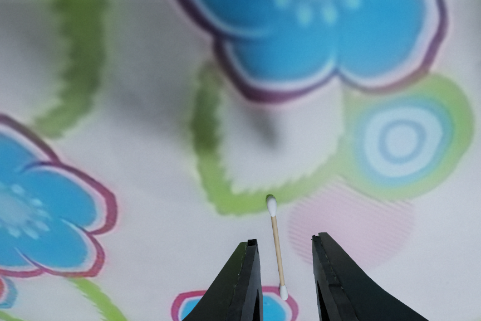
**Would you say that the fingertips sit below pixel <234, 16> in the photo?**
Yes.

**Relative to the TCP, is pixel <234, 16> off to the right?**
no

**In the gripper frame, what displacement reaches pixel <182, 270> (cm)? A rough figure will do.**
It's 5 centimeters to the left, 4 centimeters down and 3 centimeters forward.

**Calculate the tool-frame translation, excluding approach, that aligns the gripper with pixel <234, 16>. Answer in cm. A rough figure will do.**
Aligning the claw with pixel <234, 16> in the gripper's frame takes 1 centimeter to the left and 6 centimeters up.

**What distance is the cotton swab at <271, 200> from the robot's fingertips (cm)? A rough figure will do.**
Close to 3 centimeters.

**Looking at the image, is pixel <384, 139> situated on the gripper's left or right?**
Right!

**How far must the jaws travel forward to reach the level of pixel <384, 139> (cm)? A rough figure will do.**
Approximately 3 centimeters.

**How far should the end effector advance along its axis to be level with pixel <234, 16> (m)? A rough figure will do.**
Close to 0.03 meters.

